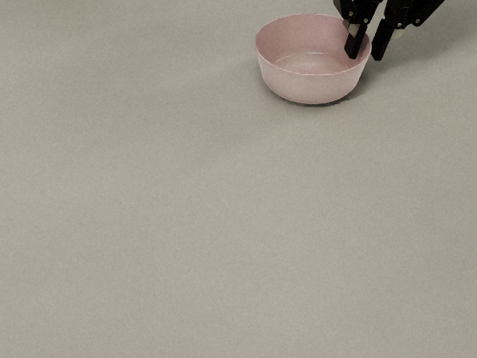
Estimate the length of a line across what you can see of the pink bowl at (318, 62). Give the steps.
Physical span: about 11.3 cm
Edges: (257, 58), (367, 58)
Span in pixels = 367 - 257 = 110 px
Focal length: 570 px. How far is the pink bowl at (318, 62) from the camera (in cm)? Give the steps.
Distance from the camera = focal length * physical span / span in pixels = 570 * 11.3 / 110 = 58.6 cm
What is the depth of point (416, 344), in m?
0.385
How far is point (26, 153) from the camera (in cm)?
52.1
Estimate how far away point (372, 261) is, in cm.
43.6
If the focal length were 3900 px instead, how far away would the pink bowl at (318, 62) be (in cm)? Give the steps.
Distance from the camera = focal length * physical span / span in pixels = 3900 * 11.3 / 110 = 400.6 cm
